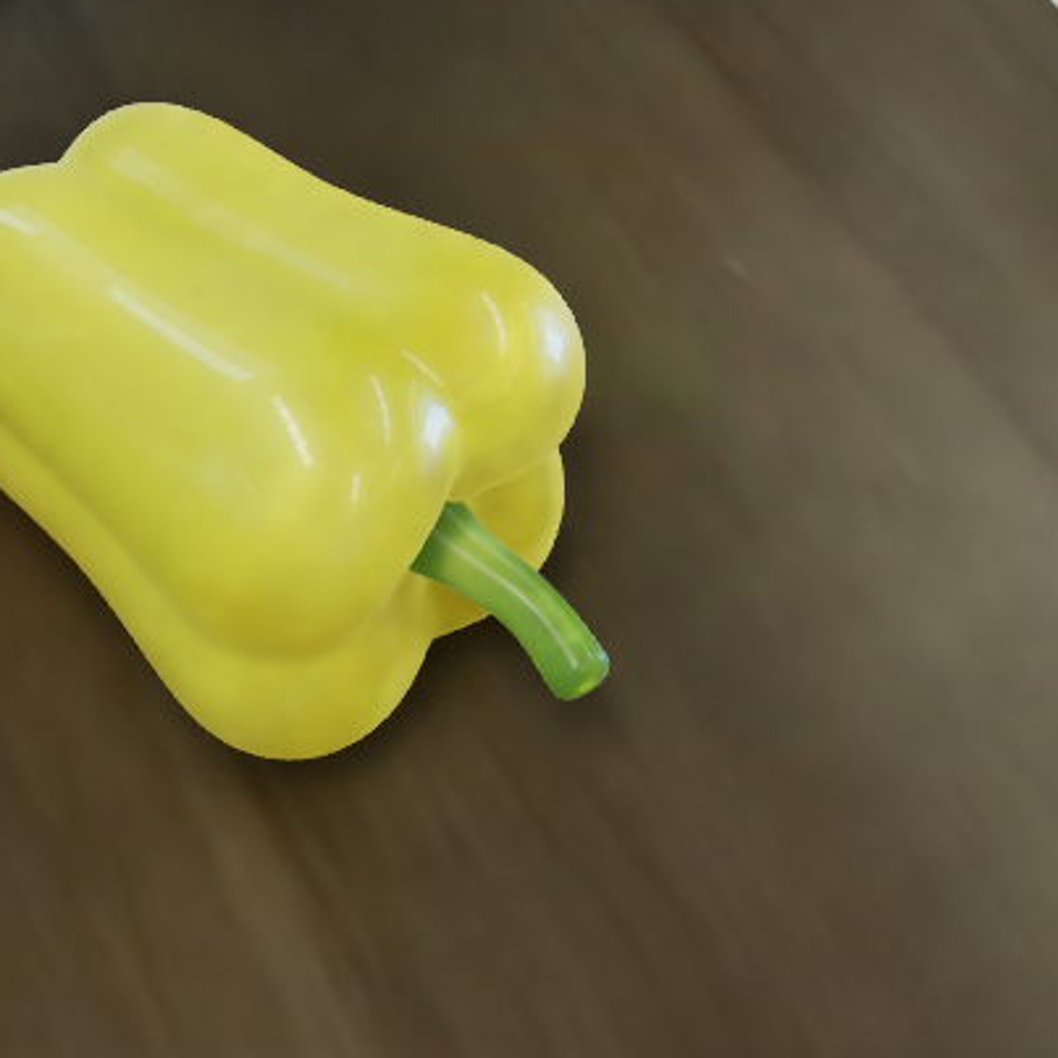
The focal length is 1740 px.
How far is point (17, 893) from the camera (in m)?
0.152
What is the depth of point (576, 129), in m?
0.228
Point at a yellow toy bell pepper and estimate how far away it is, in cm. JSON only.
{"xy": [405, 484], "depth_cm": 13.9}
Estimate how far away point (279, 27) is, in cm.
22.7
